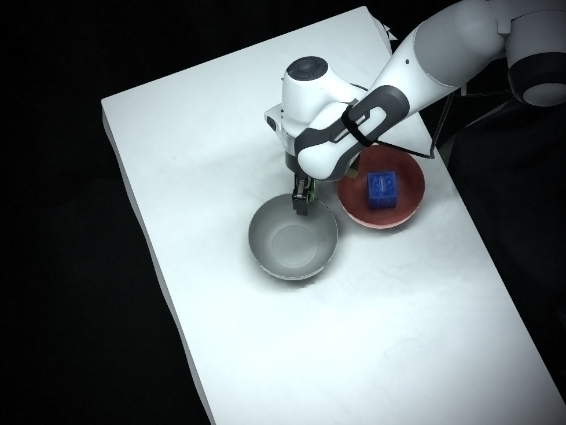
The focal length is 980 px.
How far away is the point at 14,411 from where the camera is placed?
2.58 m

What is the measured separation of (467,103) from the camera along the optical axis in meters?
2.87

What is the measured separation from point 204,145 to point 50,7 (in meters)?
0.43

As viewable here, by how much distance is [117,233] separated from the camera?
2757mm

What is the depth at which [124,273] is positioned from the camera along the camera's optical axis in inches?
106.72

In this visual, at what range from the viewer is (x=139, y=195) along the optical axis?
1.98 m

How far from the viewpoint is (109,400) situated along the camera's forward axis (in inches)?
101.50

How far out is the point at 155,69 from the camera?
2.43 meters

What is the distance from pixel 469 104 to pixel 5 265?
4.591 feet

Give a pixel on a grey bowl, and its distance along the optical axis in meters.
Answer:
(311, 245), 1.922 meters

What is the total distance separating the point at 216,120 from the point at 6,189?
0.90m

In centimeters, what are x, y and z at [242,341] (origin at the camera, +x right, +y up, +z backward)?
(-7.6, -24.3, -186.0)

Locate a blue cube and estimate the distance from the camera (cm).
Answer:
[381,190], 190.2 cm

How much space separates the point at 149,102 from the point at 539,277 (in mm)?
868

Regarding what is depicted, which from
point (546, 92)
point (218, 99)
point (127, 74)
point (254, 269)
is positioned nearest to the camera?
point (546, 92)

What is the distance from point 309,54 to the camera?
209.2 cm

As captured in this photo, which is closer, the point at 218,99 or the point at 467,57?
the point at 467,57

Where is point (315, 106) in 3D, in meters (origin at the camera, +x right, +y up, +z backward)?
(0.054, 0.178, -1.657)

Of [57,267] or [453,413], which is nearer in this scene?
[453,413]
